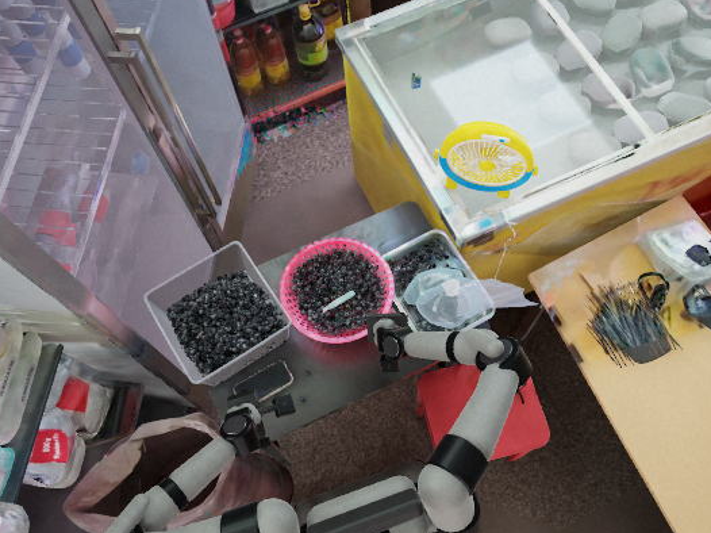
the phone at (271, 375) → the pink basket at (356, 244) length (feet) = 1.4
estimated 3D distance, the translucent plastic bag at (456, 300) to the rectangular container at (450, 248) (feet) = 0.6
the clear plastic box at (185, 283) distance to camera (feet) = 5.9
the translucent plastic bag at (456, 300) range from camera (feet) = 5.7
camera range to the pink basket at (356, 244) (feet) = 5.9
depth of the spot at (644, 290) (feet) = 6.5
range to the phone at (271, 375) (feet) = 5.7
